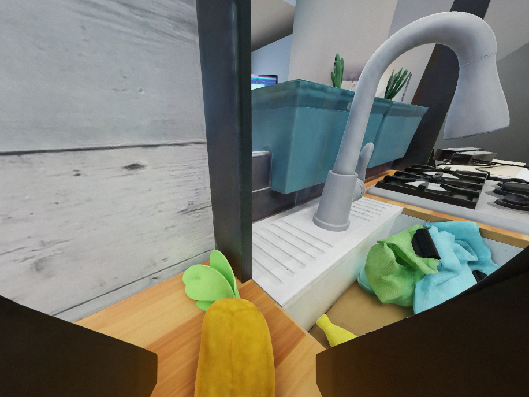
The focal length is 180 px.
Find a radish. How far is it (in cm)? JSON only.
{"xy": [387, 95], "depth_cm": 35.5}
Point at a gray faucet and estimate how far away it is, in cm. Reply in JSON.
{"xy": [472, 116], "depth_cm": 15.8}
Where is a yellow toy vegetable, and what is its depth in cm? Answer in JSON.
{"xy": [243, 395], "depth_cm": 7.5}
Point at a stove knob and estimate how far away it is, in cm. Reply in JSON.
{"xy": [518, 200], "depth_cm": 27.8}
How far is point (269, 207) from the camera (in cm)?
27.7
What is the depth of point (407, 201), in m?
0.336
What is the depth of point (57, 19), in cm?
8.6
